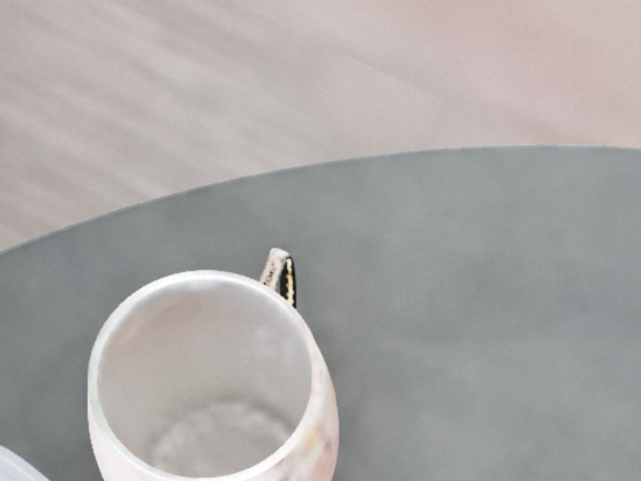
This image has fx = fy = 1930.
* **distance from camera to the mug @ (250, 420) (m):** 0.78
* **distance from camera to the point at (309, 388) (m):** 0.76
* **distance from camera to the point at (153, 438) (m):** 0.78
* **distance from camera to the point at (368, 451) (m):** 0.78
